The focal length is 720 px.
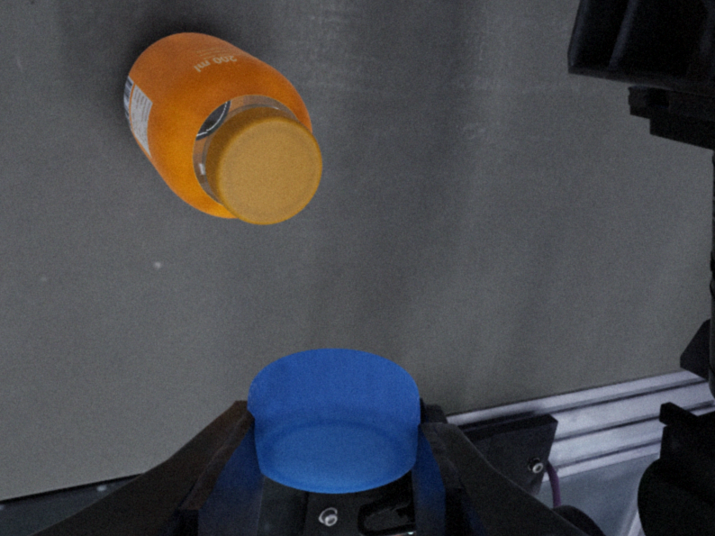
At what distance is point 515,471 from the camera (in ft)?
1.806

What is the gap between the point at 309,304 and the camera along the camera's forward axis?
42.2 centimetres

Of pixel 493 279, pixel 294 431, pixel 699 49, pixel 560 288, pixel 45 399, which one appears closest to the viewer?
pixel 294 431

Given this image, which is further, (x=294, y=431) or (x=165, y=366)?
(x=165, y=366)

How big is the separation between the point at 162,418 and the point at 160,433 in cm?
1.1

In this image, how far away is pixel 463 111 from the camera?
0.413m

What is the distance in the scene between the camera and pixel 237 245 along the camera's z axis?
384mm

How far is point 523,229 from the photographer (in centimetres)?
47.4

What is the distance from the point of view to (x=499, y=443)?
528 millimetres

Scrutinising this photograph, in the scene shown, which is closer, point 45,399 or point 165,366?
point 45,399

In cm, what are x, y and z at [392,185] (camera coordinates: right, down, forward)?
(1.9, -4.7, 41.3)

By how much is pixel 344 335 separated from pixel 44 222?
0.188 metres

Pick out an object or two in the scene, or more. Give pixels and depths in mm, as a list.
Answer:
- orange bottle cap [259, 143]: 239 mm
- blue bottle cap [366, 395]: 123 mm

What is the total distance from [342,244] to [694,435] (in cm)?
20.9

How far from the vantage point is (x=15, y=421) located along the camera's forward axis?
1.210 ft

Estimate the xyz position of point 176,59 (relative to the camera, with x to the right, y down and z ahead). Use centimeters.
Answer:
(-7.0, -8.1, 27.8)

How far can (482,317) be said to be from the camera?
0.491m

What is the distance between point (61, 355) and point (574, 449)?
1.395 ft
